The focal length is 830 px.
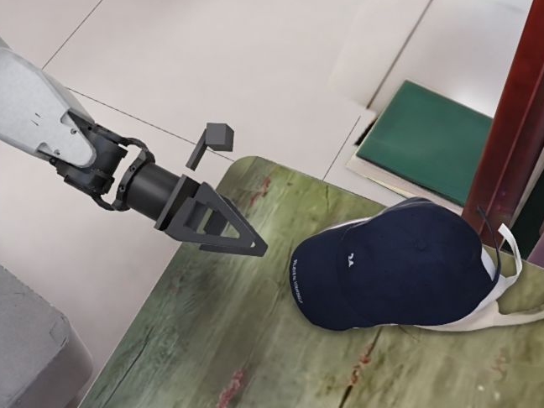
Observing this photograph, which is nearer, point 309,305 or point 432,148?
point 309,305

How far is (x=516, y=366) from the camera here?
121.4cm

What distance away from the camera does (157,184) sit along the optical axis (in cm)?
91.4

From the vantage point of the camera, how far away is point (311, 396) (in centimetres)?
120.4

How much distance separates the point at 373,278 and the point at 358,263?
0.034 metres

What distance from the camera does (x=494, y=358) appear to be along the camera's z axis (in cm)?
122.1

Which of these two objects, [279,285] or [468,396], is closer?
[468,396]

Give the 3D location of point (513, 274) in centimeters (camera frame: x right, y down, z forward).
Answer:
(37.8, 11.0, 128.8)

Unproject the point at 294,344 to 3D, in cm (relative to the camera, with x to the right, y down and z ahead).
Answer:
(3.3, 21.0, 124.4)

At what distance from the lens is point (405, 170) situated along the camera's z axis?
1958mm

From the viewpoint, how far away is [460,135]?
2003mm

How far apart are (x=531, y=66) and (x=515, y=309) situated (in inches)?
14.55

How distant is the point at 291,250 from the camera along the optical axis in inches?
52.08

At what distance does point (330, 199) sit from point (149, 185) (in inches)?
20.04

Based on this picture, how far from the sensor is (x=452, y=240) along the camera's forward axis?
3.773 ft

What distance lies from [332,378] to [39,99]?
0.585m

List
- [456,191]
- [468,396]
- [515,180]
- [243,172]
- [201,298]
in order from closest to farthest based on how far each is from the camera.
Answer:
[468,396], [201,298], [243,172], [515,180], [456,191]

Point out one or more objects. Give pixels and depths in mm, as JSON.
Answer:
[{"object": "beige cap", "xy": [483, 320], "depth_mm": 1235}, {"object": "white cap", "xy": [508, 236], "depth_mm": 1309}, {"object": "navy blue cap", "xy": [410, 269], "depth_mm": 1133}]
